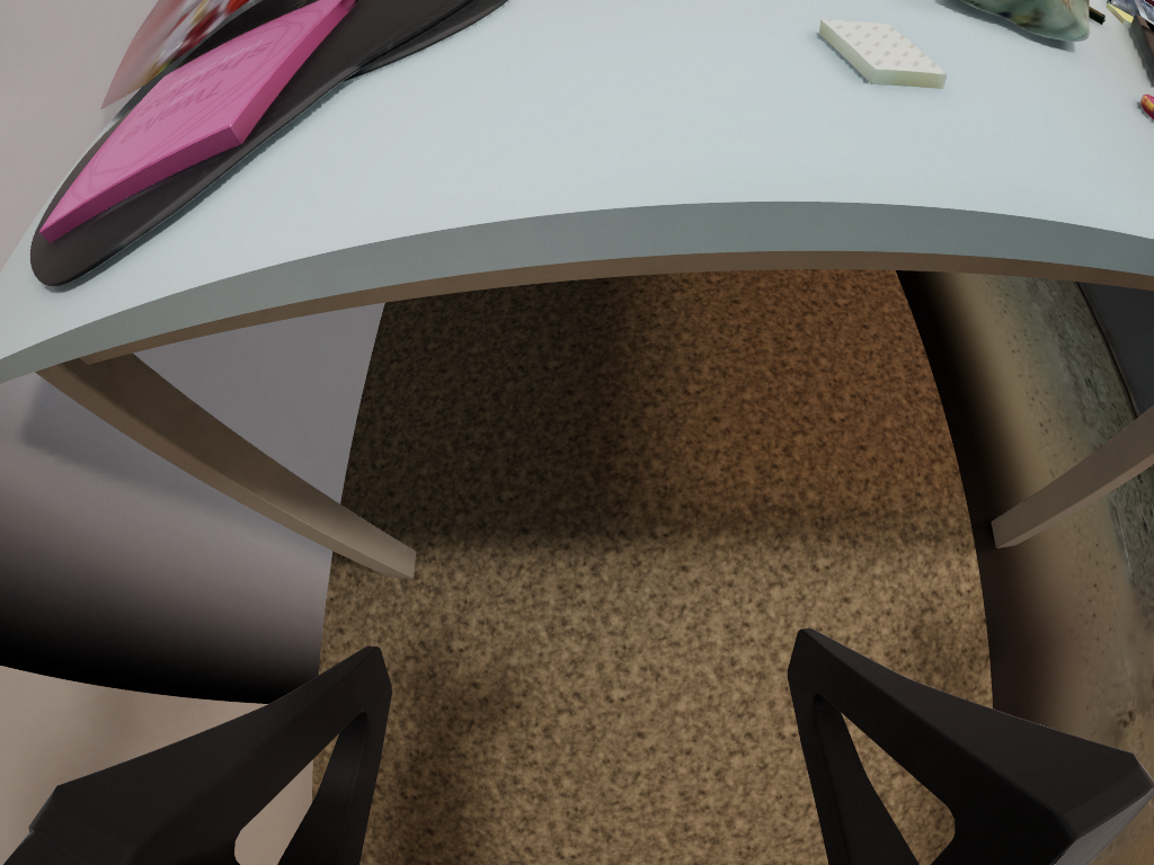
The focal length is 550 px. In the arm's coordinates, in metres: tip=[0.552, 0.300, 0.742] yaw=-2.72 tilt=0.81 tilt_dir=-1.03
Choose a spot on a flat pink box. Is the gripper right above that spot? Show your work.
Flat pink box: at (263, 56)
Going straight down, the gripper lands at: (651, 678)
Error right in the picture ≈ -0.174 m
Error up in the picture ≈ 0.292 m
Picture right, in the arm's axes = (cos(yaw), sin(yaw)) = (cos(-2.72), sin(-2.72)) = (-0.912, -0.409)
Picture up, in the arm's axes = (-sin(yaw), cos(yaw)) = (0.409, -0.912)
Move = error right × picture right + error up × picture up = -0.174 × (-0.912, -0.409) + 0.292 × (0.409, -0.912) = (0.278, -0.195) m
Goal = tip + move = (0.552, 0.300) + (0.278, -0.195) = (0.830, 0.105) m
Distance to move = √(0.278² + (-0.195)²) = 0.340 m
Lined up (within 0.02 m)? 0.340 ≥ 0.02, so no
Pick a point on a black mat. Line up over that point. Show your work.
Black mat: at (140, 216)
Going straight down, the gripper lands at: (651, 678)
Error right in the picture ≈ -0.209 m
Error up in the picture ≈ 0.177 m
Picture right, in the arm's axes = (cos(yaw), sin(yaw)) = (cos(-2.72), sin(-2.72)) = (-0.912, -0.409)
Picture up, in the arm's axes = (-sin(yaw), cos(yaw)) = (0.409, -0.912)
Move = error right × picture right + error up × picture up = -0.209 × (-0.912, -0.409) + 0.177 × (0.409, -0.912) = (0.263, -0.076) m
Goal = tip + move = (0.552, 0.300) + (0.263, -0.076) = (0.815, 0.224) m
Distance to move = √(0.263² + (-0.076)²) = 0.274 m
Lined up before the move (within 0.02 m)? 0.274 ≥ 0.02, so no
